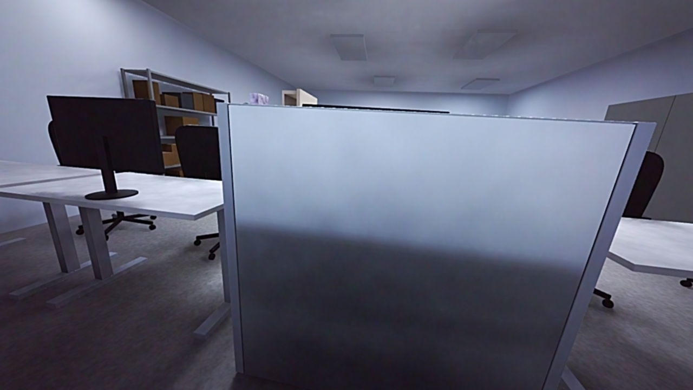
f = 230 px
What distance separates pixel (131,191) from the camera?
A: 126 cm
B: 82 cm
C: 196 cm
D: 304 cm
A: 126 cm
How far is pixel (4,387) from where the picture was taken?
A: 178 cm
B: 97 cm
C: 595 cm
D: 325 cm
B: 97 cm
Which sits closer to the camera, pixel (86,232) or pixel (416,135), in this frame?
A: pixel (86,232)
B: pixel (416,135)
B: pixel (416,135)
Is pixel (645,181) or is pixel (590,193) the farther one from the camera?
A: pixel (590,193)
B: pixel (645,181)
B: pixel (645,181)
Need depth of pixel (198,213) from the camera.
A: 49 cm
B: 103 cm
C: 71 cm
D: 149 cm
B: 103 cm
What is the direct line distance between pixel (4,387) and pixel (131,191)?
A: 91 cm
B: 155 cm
A: 91 cm
